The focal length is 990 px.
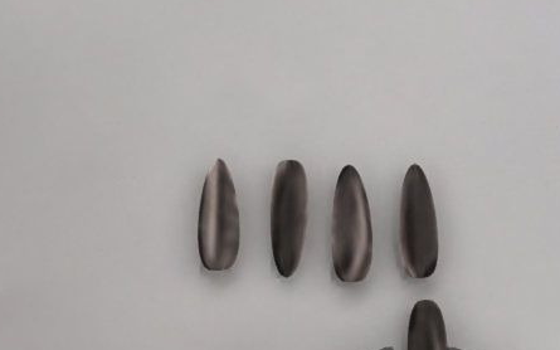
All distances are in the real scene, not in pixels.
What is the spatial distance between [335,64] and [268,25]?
21 millimetres

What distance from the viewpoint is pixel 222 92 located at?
258 millimetres

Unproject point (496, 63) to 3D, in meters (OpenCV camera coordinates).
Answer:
(0.056, -0.029, 0.254)

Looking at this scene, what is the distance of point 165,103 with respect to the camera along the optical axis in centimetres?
25.8

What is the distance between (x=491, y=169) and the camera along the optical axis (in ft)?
0.804

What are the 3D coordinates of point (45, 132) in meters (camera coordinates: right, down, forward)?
(-0.059, -0.011, 0.259)

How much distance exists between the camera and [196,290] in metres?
0.243

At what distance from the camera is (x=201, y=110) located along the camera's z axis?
257 mm

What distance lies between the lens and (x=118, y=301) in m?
0.243

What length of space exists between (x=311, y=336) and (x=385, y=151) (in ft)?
0.163

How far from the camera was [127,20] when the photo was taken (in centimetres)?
26.6

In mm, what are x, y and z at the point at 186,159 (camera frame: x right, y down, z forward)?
(-23, -4, 253)

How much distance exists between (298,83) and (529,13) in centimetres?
6.4

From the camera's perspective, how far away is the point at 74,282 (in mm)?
246

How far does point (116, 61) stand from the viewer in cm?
26.3
